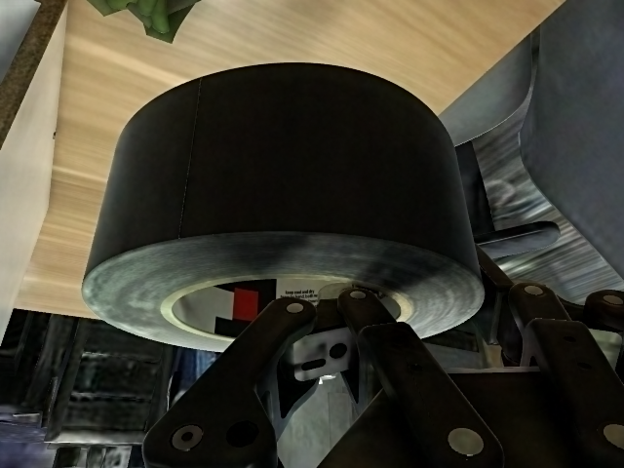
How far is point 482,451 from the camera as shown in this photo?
0.068 metres

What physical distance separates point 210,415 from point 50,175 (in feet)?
1.495

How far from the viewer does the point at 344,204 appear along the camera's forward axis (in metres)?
0.095

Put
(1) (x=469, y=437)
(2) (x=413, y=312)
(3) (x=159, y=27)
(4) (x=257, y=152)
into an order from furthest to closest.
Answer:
(3) (x=159, y=27) > (2) (x=413, y=312) > (4) (x=257, y=152) > (1) (x=469, y=437)

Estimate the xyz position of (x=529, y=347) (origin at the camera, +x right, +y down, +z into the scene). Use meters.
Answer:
(0.051, 0.027, 0.101)

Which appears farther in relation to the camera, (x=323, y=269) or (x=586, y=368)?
(x=323, y=269)

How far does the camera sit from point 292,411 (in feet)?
0.376

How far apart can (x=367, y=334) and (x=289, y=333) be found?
2.1 cm

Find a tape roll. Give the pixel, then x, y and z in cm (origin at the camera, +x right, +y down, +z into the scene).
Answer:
(370, 163), at (1.4, -1.7, 10.2)

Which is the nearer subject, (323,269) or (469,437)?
(469,437)

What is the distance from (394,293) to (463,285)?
19mm

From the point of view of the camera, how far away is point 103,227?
0.372ft

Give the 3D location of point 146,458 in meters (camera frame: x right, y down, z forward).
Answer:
(-0.029, 0.039, 0.075)

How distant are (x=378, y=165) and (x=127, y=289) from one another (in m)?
0.076

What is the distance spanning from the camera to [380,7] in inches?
11.96

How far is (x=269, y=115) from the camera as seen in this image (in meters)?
0.104

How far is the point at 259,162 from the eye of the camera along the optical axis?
9.8cm

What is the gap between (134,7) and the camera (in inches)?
9.66
